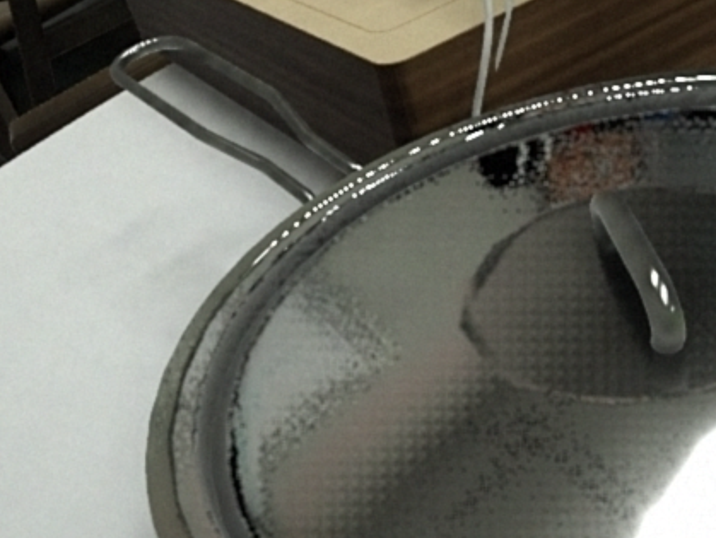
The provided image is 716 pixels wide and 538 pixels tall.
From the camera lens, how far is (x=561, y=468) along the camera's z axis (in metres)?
0.08

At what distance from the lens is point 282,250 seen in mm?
125

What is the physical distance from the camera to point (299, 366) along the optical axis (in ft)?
0.34

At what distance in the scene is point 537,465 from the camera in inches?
3.23

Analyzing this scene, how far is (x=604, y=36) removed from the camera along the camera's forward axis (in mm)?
174

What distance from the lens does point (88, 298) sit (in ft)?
0.60

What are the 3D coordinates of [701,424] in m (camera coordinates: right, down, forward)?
(0.027, 0.012, 0.080)

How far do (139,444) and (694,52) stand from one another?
0.381 ft

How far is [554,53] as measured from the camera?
17.0cm

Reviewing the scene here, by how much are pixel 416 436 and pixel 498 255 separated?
0.03 meters

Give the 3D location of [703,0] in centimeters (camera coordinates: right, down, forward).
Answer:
(5.9, -4.6, 18.1)

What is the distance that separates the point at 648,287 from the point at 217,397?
0.05 metres

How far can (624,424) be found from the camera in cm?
8.2

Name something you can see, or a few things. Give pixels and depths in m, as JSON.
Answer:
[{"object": "domed steel lid", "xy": [540, 477], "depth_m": 0.081}]
